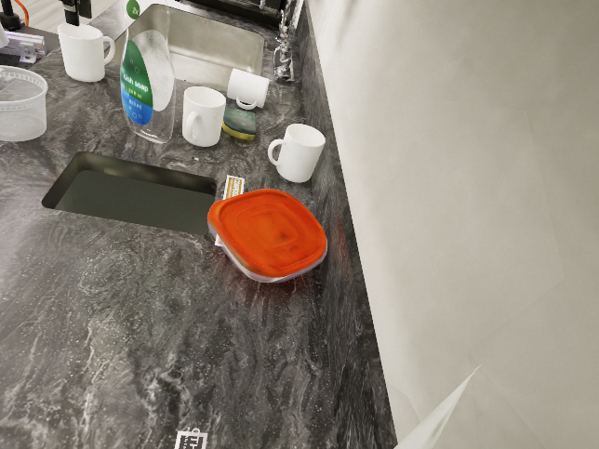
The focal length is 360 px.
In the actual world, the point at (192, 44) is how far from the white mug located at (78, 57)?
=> 686mm
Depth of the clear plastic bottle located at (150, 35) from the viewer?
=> 552mm
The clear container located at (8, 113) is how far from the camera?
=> 530mm
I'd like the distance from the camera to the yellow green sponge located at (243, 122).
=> 783mm
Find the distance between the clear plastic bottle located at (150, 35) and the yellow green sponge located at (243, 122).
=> 264mm
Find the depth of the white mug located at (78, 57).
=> 709mm
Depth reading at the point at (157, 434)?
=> 344mm
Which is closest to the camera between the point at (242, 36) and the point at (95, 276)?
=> the point at (95, 276)
